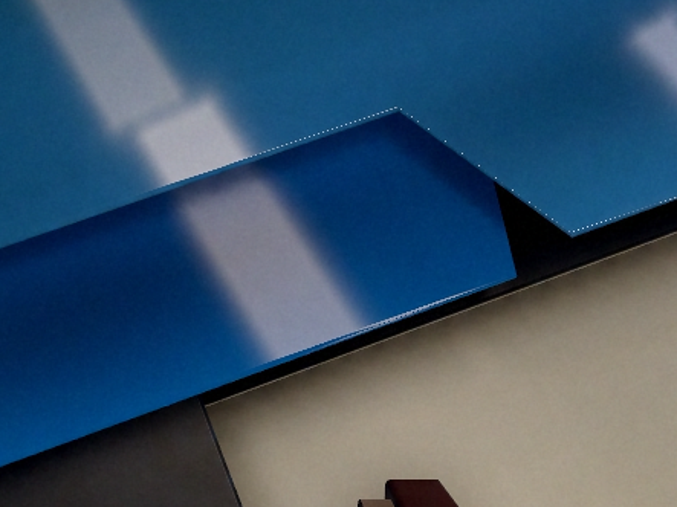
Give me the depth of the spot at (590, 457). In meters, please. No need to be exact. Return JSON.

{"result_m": 0.10}

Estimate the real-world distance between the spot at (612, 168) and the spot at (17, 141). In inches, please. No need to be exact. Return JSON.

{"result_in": 2}

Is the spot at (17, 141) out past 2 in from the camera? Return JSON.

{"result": true}

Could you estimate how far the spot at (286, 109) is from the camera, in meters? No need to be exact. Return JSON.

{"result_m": 0.09}

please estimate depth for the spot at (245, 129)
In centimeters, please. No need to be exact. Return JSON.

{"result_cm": 9}

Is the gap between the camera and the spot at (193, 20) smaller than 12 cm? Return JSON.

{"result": true}

